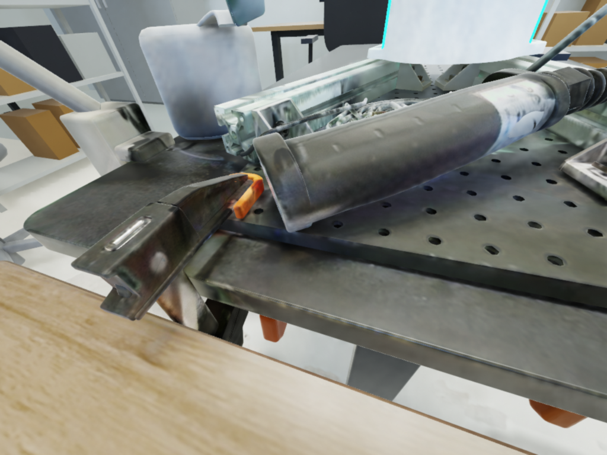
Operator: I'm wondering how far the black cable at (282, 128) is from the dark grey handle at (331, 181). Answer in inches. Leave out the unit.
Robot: 3.4
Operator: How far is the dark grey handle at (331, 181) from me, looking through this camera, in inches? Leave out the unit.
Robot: 4.2
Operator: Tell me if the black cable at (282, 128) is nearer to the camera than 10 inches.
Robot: Yes
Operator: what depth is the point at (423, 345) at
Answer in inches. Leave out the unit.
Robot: 3.8
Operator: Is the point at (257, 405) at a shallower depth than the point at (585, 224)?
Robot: Yes
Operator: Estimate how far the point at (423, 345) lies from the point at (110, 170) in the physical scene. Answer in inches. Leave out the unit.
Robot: 12.9
